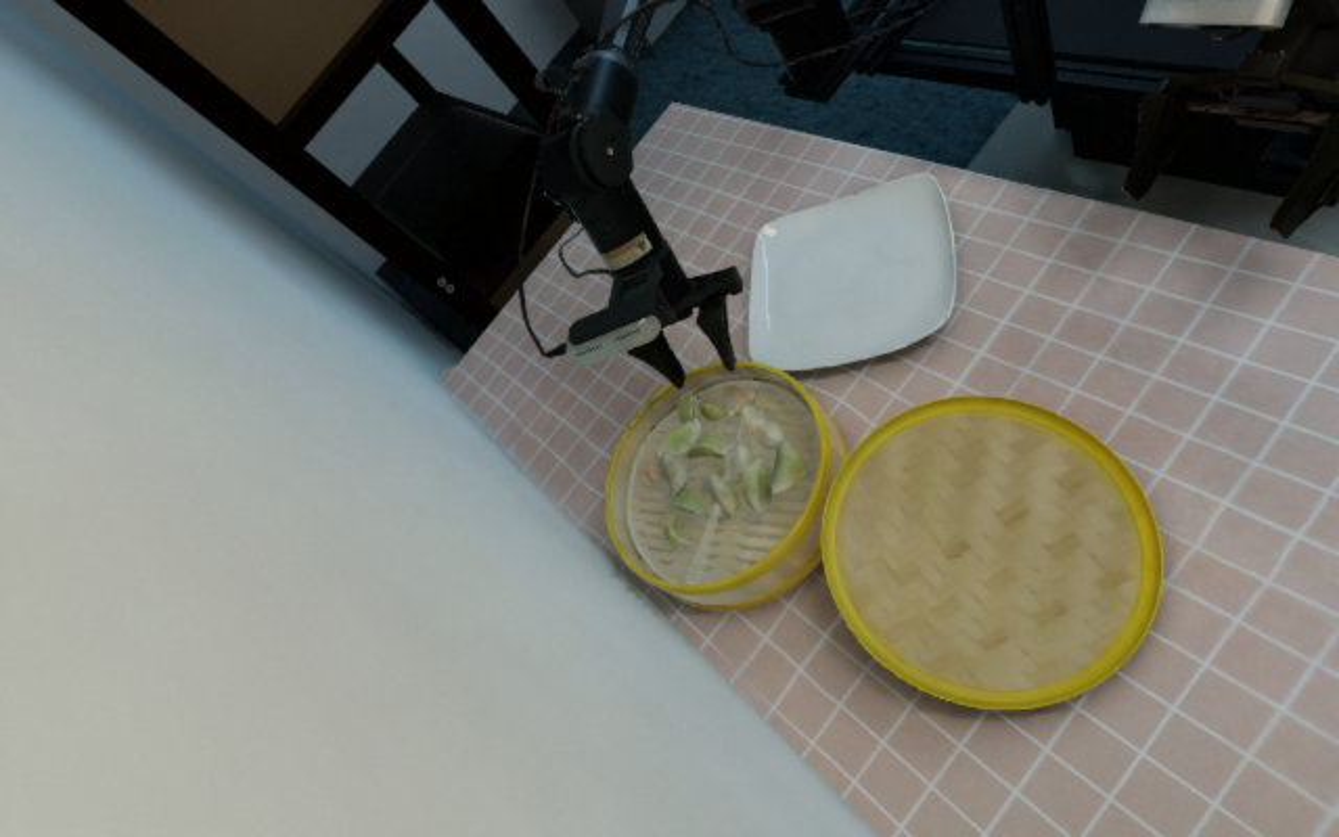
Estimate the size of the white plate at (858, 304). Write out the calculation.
Physical size ~ 23.8 cm
Edge pixels: (749, 312), (953, 246)
Apparent size = sqrt((953 - 749)**2 + (312 - 246)**2) = 214 px
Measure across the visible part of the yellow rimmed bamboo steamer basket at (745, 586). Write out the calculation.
Physical size ~ 26.3 cm
Edge pixels: (692, 604), (753, 362)
Apparent size = sqrt((753 - 692)**2 + (604 - 362)**2) = 250 px
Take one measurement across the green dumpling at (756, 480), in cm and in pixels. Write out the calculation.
Physical size ~ 5.5 cm
Edge pixels: (756, 458), (756, 512)
Apparent size = 512 - 458 = 54 px
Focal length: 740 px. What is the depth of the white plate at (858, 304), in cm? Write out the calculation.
Distance from the camera = focal length * physical size / apparent size = 740 * 23.8 / 214 = 82.3 cm
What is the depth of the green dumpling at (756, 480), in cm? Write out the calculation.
Distance from the camera = focal length * physical size / apparent size = 740 * 5.5 / 54 = 75.4 cm
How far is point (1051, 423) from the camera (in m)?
0.62
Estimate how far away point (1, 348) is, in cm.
29.1
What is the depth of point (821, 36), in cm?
96.4
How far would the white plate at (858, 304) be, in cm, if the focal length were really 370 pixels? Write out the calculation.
Distance from the camera = focal length * physical size / apparent size = 370 * 23.8 / 214 = 41.1 cm
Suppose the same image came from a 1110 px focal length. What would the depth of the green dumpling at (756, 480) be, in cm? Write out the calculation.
Distance from the camera = focal length * physical size / apparent size = 1110 * 5.5 / 54 = 113.1 cm
